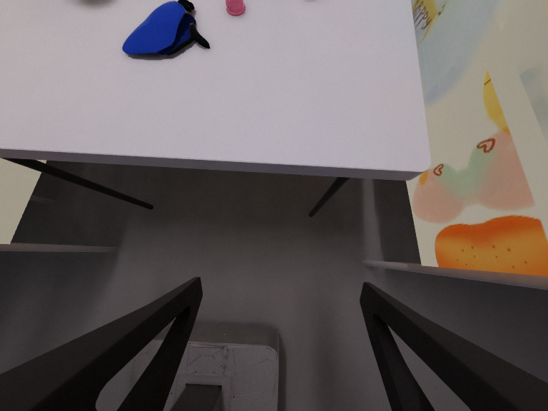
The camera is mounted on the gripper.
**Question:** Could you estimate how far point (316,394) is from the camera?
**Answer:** 84.4cm

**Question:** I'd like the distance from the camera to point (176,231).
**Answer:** 102.3cm

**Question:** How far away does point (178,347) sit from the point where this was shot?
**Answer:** 8.8cm

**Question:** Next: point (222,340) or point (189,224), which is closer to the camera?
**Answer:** Point (222,340)

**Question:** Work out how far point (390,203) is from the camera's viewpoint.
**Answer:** 104.0cm

